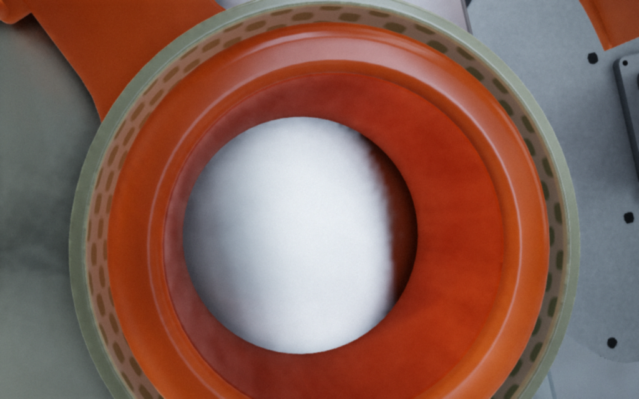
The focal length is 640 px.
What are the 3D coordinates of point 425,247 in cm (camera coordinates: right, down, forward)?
(2.4, 1.1, 14.4)

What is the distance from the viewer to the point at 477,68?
108mm

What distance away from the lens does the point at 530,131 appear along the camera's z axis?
0.355 ft

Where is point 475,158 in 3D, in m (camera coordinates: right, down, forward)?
(0.026, -0.007, 0.106)

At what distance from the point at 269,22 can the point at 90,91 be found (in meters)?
0.051

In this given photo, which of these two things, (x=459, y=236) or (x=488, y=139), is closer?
(x=488, y=139)

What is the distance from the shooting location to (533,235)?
0.340ft

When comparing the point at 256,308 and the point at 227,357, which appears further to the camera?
the point at 256,308

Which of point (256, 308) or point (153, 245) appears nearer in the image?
point (153, 245)

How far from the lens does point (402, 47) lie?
101 millimetres

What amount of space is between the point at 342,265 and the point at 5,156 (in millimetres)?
78

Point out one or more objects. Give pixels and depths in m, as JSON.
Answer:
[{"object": "orange tape dispenser", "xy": [499, 206], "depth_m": 0.105}]

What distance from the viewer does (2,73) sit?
0.138 m

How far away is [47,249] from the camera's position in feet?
0.456

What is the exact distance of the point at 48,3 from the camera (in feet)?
0.441

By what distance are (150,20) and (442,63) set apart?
2.71 inches

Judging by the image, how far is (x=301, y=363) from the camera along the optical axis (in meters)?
0.136

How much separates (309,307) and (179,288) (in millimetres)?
43
